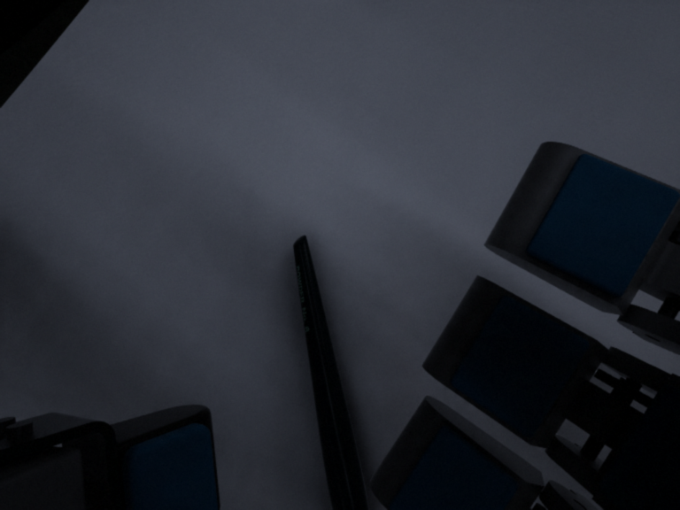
<question>distance camera the makeup brush at <324, 368>
In millimeters, please.</question>
<answer>Around 163 mm.</answer>
<question>Tell me the depth offset from the point at <529, 407> to the point at <249, 325>. In millimeters, please.</question>
<answer>93 mm behind.</answer>
<question>How far into the scene is the point at <631, 352>, counting from the camera (millimeters)?</question>
<answer>157 mm.</answer>
<question>Is the distance from the camera to the point at <227, 338> smaller than the distance from the camera to the point at <556, 377>? Reply YES or NO.</question>
<answer>NO</answer>
<question>If I'm looking through this camera, how far away is the point at <397, 362> (millimeters)?</question>
<answer>Around 169 mm.</answer>
<question>Camera distance of the point at <187, 389> (millimeters)?</question>
<answer>180 mm.</answer>
